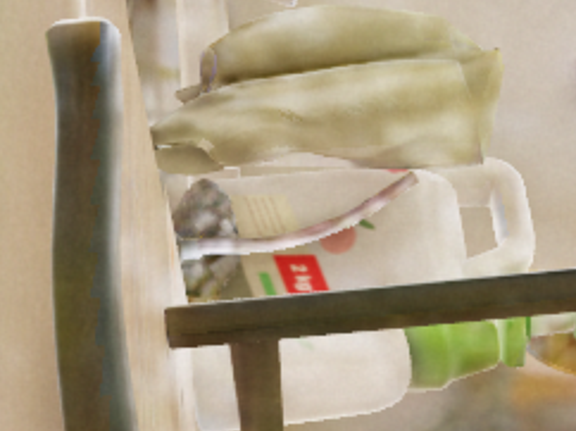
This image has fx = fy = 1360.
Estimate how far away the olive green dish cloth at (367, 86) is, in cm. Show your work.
Actual size ≈ 20.1 cm
Endpoints: (176, 92), (502, 83)
Size in the image = √((502 − 176)² + (92 − 83)²) = 326 px
Distance = focal length × actual size / size in the image = 1360 × 20.1 / 326 = 83.9 cm
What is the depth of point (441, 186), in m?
0.88
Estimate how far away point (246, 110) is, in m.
0.81
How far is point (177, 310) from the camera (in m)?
0.57
